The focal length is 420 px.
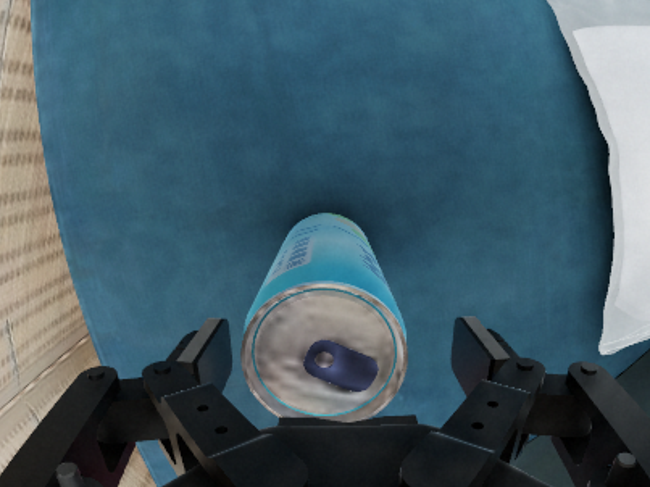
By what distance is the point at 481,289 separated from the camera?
275mm

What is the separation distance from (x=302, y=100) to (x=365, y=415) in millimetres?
191

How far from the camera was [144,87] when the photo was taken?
0.248 metres

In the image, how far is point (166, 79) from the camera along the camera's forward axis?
247 mm

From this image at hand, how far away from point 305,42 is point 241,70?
0.044 m

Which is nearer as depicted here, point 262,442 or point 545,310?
point 262,442

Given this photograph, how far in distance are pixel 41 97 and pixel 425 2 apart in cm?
28.1

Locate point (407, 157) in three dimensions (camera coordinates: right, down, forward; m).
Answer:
(0.052, -0.055, 0.257)

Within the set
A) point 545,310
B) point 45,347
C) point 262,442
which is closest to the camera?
point 262,442

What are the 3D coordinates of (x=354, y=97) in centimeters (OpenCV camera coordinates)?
(1.8, -9.1, 25.0)

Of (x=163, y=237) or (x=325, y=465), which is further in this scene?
(x=163, y=237)

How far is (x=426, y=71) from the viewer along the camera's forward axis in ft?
0.804

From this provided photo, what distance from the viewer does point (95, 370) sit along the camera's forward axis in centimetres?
9.8

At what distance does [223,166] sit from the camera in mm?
259

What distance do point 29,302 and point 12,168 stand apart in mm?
181

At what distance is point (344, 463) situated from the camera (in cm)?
7.1

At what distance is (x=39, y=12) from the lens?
0.769 ft
